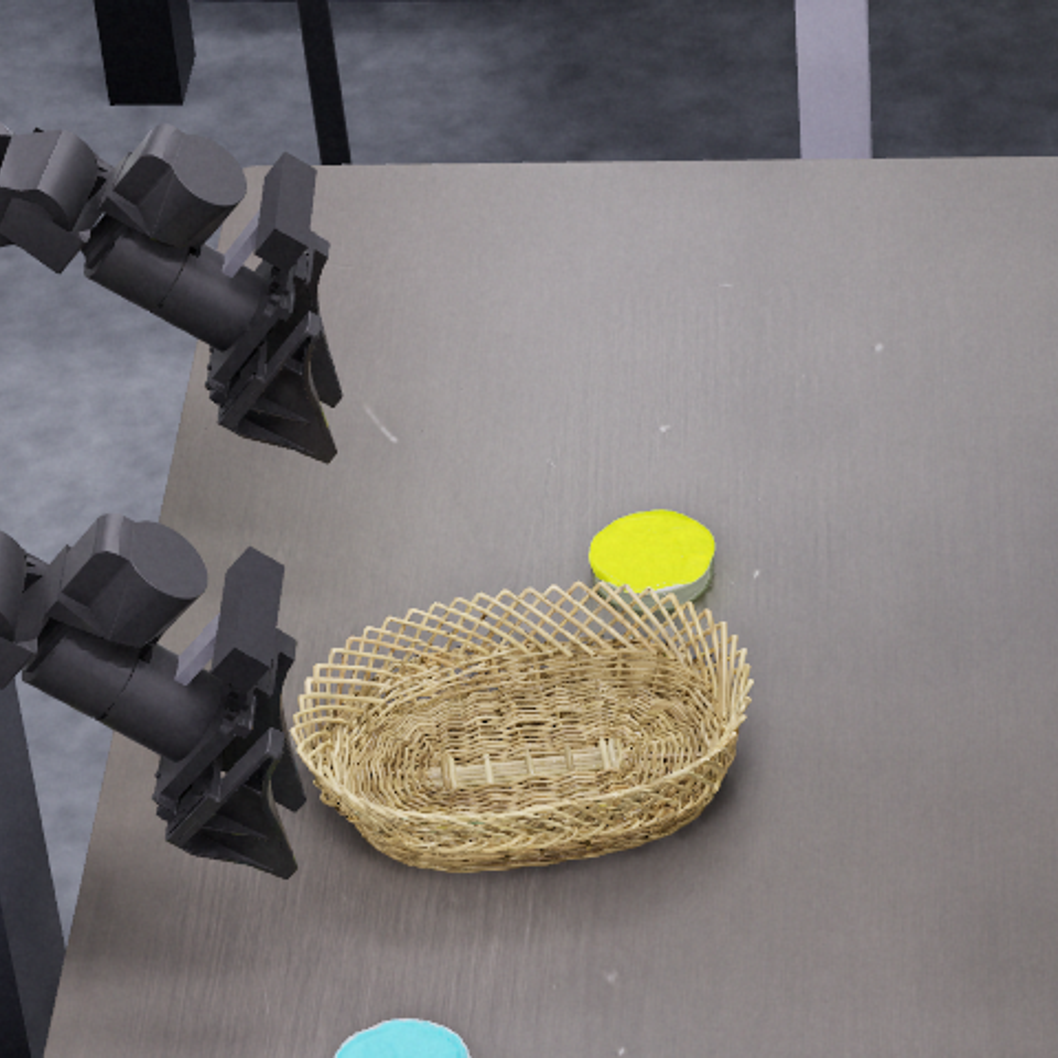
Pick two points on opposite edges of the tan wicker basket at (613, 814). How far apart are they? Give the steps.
Actual span ≈ 30.1 cm
Edge pixels: (304, 761), (746, 693)
Span in pixels = sqrt((746 - 304)^2 + (761 - 693)^2) = 447 px
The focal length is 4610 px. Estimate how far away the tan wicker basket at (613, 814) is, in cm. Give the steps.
Depth = focal length * actual span / span in pixels = 4610 * 30.1 / 447 = 310.4 cm
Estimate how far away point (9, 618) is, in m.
2.637
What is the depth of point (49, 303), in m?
4.854
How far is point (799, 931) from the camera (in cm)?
302.3
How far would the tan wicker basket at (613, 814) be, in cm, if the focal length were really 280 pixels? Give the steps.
Depth = focal length * actual span / span in pixels = 280 * 30.1 / 447 = 18.9 cm
